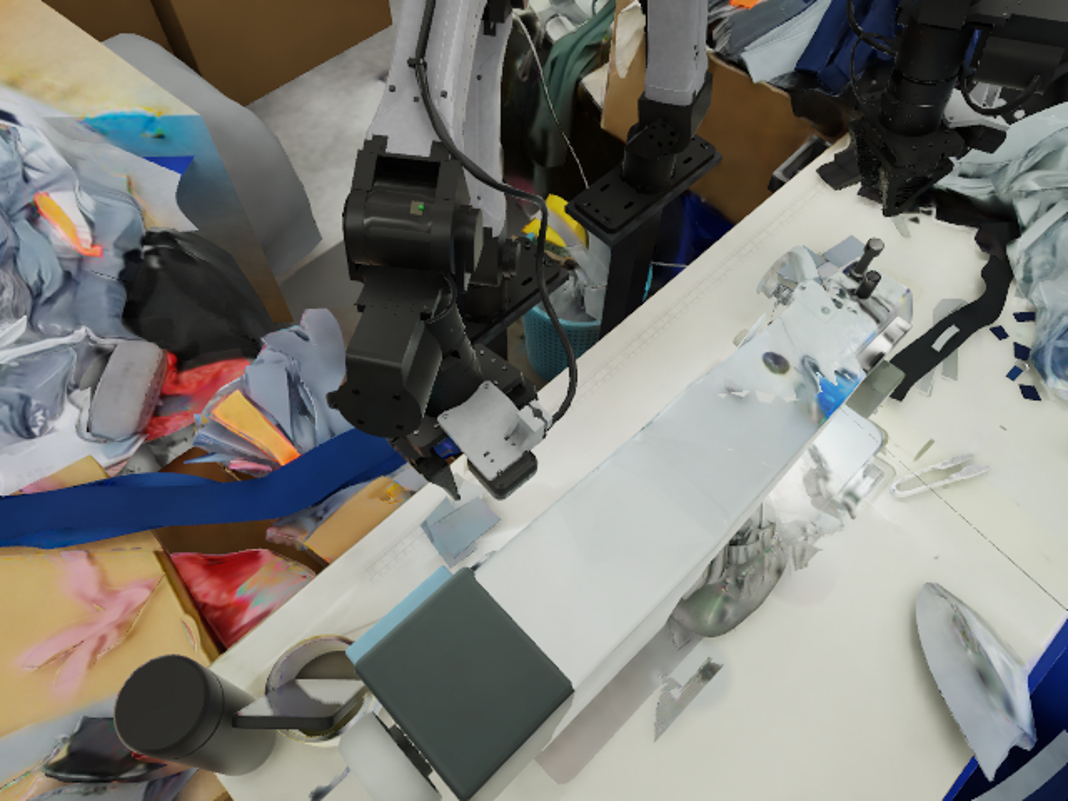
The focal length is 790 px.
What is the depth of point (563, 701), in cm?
49.3
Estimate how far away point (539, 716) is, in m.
0.486
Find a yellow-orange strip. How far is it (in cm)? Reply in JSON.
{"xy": [267, 434], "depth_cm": 82.4}
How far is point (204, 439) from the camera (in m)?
0.798
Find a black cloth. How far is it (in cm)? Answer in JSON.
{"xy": [186, 267], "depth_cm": 108.3}
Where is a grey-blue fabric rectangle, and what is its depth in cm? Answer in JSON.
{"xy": [463, 534], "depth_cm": 77.9}
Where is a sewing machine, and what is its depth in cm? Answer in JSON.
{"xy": [593, 636], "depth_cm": 51.1}
